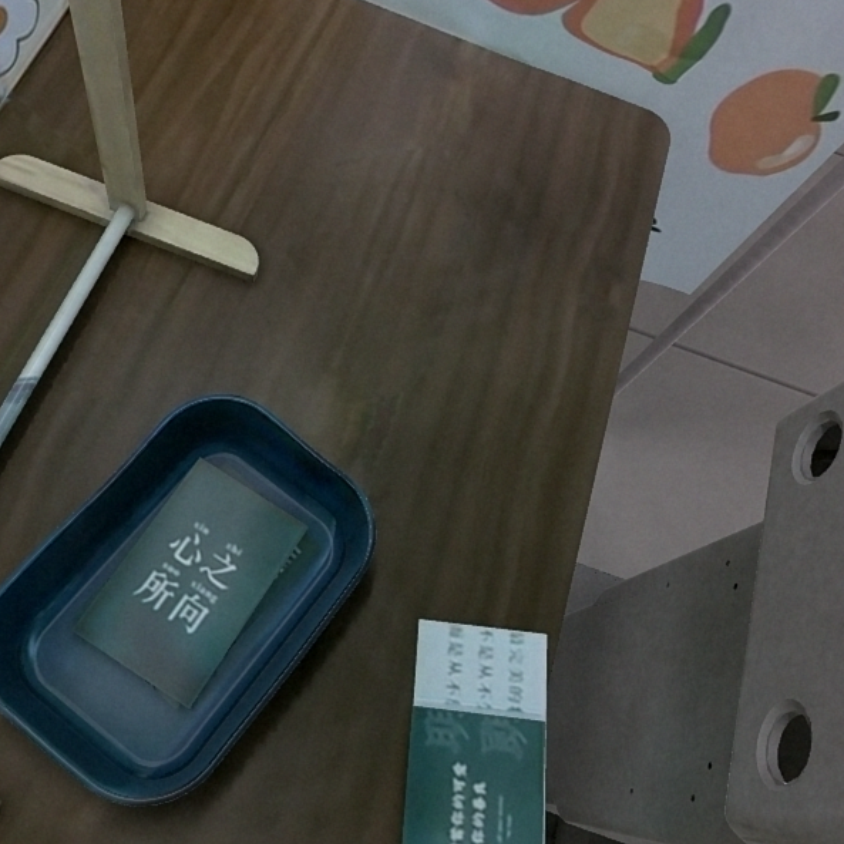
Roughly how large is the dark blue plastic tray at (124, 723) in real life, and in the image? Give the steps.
True span ≈ 24.6 cm
Opposite edges: (45, 752), (302, 439)
Span in pixels = √((302 - 45)² + (752 - 439)²) = 405 px
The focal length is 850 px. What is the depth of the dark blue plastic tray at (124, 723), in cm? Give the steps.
Distance from the camera = focal length · true span / span in pixels = 850 · 24.6 / 405 = 51.6 cm
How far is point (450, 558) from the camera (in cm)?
62.7
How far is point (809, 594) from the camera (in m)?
0.32
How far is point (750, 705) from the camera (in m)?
0.33
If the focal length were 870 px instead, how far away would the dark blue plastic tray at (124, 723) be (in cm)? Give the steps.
Distance from the camera = focal length · true span / span in pixels = 870 · 24.6 / 405 = 52.8 cm
